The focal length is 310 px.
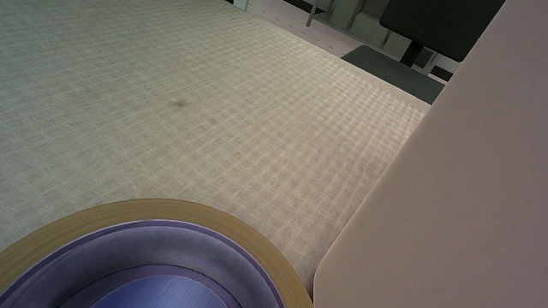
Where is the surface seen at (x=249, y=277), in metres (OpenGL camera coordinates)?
(-0.009, -0.043, -0.107)

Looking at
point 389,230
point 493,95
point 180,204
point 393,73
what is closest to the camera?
point 493,95

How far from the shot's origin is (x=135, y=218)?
0.327 feet

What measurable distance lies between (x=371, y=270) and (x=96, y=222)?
8.5 centimetres

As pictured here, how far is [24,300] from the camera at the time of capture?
83mm

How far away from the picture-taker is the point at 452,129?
0.074 m

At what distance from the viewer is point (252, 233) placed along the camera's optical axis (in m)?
0.109

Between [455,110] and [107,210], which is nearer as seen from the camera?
[455,110]

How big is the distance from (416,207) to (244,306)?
0.075 m

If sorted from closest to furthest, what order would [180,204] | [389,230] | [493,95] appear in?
[493,95] < [389,230] < [180,204]

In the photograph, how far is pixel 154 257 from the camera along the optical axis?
11.6cm

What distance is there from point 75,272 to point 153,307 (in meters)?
0.038

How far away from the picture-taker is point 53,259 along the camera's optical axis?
86 millimetres

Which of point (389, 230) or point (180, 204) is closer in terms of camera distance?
point (389, 230)

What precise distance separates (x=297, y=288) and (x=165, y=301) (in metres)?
0.040

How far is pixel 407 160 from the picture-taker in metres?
0.090

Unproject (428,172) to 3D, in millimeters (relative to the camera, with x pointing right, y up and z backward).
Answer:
(39, -5, -78)

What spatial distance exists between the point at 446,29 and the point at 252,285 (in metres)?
1.469

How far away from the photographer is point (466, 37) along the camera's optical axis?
1.241m

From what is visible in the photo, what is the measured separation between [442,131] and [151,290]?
0.288ft

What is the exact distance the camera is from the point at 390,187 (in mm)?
95

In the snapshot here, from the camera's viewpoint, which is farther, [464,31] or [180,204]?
[464,31]

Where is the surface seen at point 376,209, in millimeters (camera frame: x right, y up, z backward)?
(33, -18, -99)
